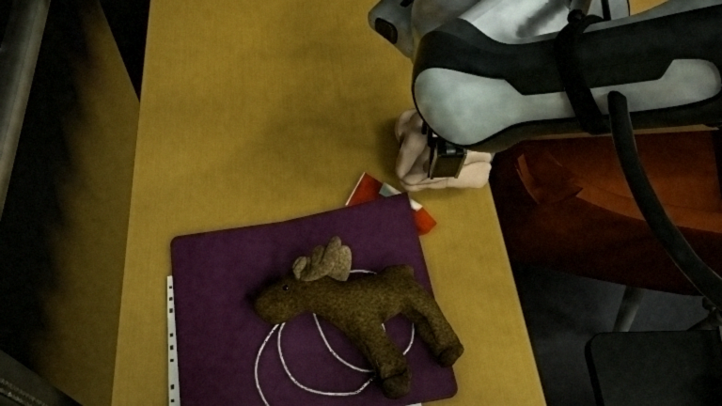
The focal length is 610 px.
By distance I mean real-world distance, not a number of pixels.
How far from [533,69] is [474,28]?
0.215 feet

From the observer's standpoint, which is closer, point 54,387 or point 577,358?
point 54,387

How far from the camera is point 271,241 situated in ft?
2.40

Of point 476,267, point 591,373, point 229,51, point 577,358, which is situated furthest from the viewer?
point 577,358

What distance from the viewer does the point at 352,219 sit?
2.467ft

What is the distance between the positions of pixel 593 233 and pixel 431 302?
1.044 ft

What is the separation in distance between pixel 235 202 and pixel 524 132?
0.45 metres

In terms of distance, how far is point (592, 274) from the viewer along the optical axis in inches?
43.49

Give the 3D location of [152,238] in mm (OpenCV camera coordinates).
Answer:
(-251, 43, 734)

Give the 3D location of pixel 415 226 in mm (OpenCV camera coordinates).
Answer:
(67, 30, 751)

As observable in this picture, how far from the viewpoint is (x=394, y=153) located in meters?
0.82

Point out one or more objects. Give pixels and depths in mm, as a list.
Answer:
- brown plush animal (352, 303): 636 mm

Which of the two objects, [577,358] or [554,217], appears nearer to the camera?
[554,217]

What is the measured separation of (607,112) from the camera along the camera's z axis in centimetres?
34.9

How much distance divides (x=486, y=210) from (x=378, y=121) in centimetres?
19.4

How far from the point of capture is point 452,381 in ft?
2.15

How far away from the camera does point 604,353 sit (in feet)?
2.21

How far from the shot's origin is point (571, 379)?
143.2cm
